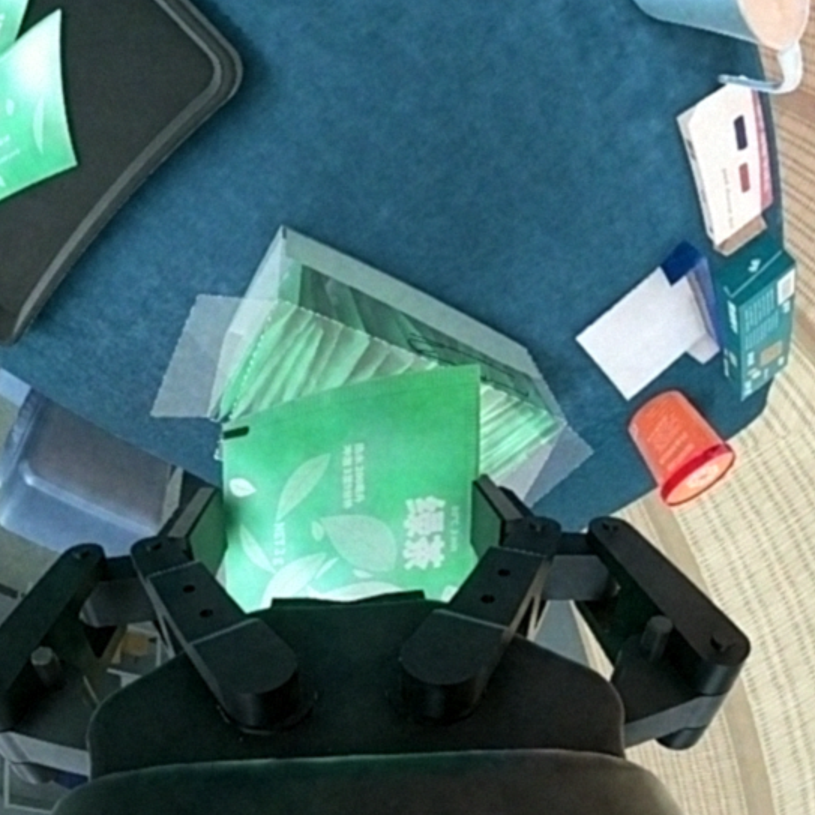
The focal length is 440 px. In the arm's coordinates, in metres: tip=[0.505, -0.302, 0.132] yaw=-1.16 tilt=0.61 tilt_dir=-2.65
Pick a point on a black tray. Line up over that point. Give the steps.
Black tray: at (9, 260)
Spot straight below the gripper: (324, 318)
Gap right in the image: about -0.233 m
Gap up in the image: about 0.026 m
Image right, in the arm's axes = (cos(yaw), sin(yaw)) = (cos(-1.16), sin(-1.16)) = (0.399, -0.917)
Image up, in the arm's axes = (-sin(yaw), cos(yaw)) = (0.917, 0.399)
Move = gap right * image right + gap up * image up = -0.233 * (0.399, -0.917) + 0.026 * (0.917, 0.399) = (-0.069, 0.224) m
Target = tip + move = (0.505, -0.302) + (-0.069, 0.224) = (0.436, -0.078) m
Distance to move = sqrt((-0.069)^2 + 0.224^2) = 0.234 m
Lined up already (within 0.02 m)? 0.234 >= 0.02, so no
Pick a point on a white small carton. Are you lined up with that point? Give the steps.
White small carton: at (725, 165)
Spot straight below the gripper: (324, 318)
Gap right in the image: about 0.327 m
Gap up in the image: about 0.085 m
Image right, in the arm's axes = (cos(yaw), sin(yaw)) = (cos(-1.16), sin(-1.16)) = (0.399, -0.917)
Image up, in the arm's axes = (-sin(yaw), cos(yaw)) = (0.917, 0.399)
Move = gap right * image right + gap up * image up = 0.327 * (0.399, -0.917) + 0.085 * (0.917, 0.399) = (0.208, -0.266) m
Target = tip + move = (0.505, -0.302) + (0.208, -0.266) = (0.713, -0.568) m
Distance to move = sqrt(0.208^2 + (-0.266)^2) = 0.338 m
Lined up (within 0.02 m)? 0.338 >= 0.02, so no
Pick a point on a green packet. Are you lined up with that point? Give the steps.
Green packet: at (30, 113)
Spot straight below the gripper: (324, 318)
Gap right in the image: about -0.170 m
Gap up in the image: about 0.125 m
Image right, in the arm's axes = (cos(yaw), sin(yaw)) = (cos(-1.16), sin(-1.16)) = (0.399, -0.917)
Image up, in the arm's axes = (-sin(yaw), cos(yaw)) = (0.917, 0.399)
Move = gap right * image right + gap up * image up = -0.170 * (0.399, -0.917) + 0.125 * (0.917, 0.399) = (0.047, 0.206) m
Target = tip + move = (0.505, -0.302) + (0.047, 0.206) = (0.552, -0.096) m
Distance to move = sqrt(0.047^2 + 0.206^2) = 0.211 m
Lined up (within 0.02 m)? 0.211 >= 0.02, so no
